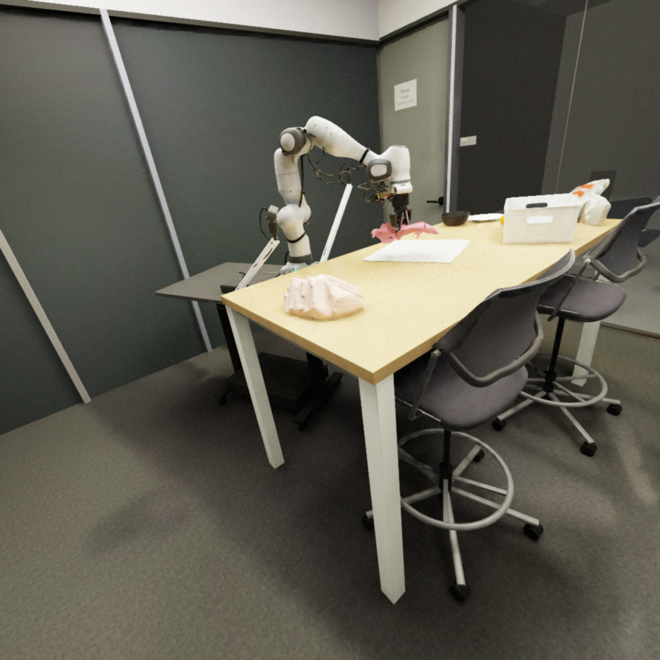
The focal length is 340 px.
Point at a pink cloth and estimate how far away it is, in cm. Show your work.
Pixel: (390, 232)
Edges: (372, 235), (430, 225)
Apparent size = sqrt((430 - 372)^2 + (235 - 225)^2) = 59 px
Actual size ≈ 25.4 cm
Depth = focal length * actual size / apparent size = 340 * 25.4 / 59 = 146.4 cm
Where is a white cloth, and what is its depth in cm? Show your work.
Pixel: (401, 247)
Edges: (376, 251), (462, 251)
Apparent size = 462 - 376 = 86 px
Actual size ≈ 41.8 cm
Depth = focal length * actual size / apparent size = 340 * 41.8 / 86 = 165.3 cm
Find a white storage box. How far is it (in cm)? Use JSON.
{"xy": [521, 224], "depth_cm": 153.0}
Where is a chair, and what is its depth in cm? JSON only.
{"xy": [491, 379], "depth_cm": 90.6}
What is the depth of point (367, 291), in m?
1.27
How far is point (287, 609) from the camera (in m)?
1.25
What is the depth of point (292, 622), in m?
1.21
